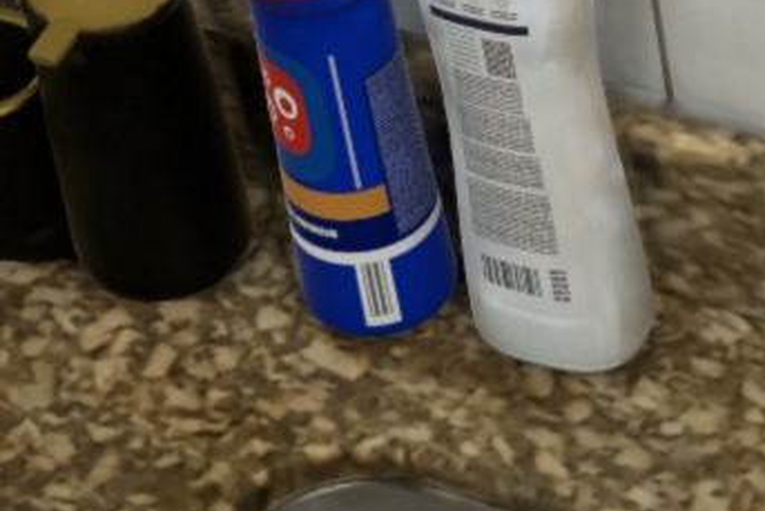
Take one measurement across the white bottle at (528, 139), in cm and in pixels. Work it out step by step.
Actual span ~ 6.5 cm
Endpoints: (453, 153), (610, 125)
Span in the image = sqrt((610 - 453)**2 + (153 - 125)**2) = 159 px
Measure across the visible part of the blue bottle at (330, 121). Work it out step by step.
Actual span ~ 5.9 cm
Endpoints: (274, 132), (417, 105)
Span in the image = sqrt((417 - 274)**2 + (132 - 105)**2) = 146 px
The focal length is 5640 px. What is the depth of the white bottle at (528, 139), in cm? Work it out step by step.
Distance from the camera = focal length * actual span / span in the image = 5640 * 6.5 / 159 = 230.6 cm
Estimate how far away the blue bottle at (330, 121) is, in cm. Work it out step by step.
Distance from the camera = focal length * actual span / span in the image = 5640 * 5.9 / 146 = 227.9 cm
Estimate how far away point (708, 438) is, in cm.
230.0
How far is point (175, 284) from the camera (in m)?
2.38
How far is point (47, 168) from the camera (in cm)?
238.4
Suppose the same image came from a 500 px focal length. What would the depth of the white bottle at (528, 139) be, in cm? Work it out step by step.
Distance from the camera = focal length * actual span / span in the image = 500 * 6.5 / 159 = 20.4 cm
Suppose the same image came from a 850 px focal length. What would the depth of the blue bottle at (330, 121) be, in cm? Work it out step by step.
Distance from the camera = focal length * actual span / span in the image = 850 * 5.9 / 146 = 34.3 cm
